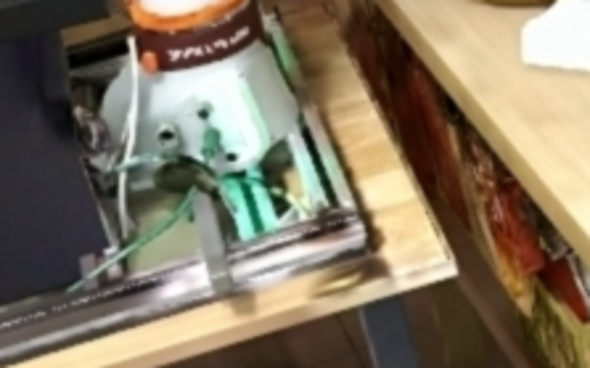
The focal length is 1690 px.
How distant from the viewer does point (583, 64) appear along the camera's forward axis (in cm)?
163.2

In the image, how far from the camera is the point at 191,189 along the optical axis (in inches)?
64.41

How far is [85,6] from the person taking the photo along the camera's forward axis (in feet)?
3.478

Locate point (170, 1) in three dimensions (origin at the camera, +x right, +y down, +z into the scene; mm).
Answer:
(-120, -176, 1646)

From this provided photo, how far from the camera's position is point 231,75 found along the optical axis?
167.7 centimetres

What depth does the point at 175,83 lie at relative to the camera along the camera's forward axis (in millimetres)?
1683

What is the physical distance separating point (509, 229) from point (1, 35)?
0.872 meters

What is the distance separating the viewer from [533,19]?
1.718m

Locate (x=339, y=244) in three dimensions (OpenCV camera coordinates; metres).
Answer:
(0.042, 0.057, 1.584)

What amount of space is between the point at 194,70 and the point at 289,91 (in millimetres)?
129

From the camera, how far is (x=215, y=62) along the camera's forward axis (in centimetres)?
167.6

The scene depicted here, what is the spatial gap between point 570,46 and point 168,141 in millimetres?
410

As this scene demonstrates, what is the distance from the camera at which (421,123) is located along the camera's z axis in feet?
7.103

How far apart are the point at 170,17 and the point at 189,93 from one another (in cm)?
8.3

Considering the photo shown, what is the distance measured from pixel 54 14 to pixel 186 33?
1.976 feet

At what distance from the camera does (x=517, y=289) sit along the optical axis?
6.116ft

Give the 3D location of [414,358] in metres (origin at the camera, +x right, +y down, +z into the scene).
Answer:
(0.134, 0.196, 1.886)

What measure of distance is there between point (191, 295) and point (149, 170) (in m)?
0.190
